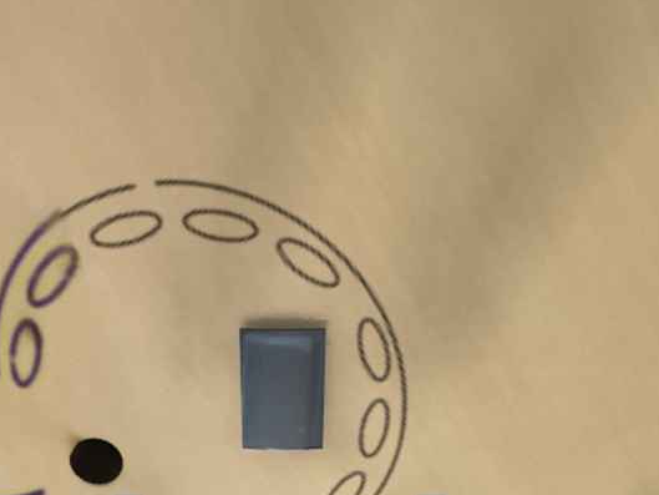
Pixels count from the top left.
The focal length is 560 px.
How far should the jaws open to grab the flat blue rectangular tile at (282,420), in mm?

Approximately 15 mm.

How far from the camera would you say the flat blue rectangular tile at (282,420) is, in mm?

Depth: 107 mm.

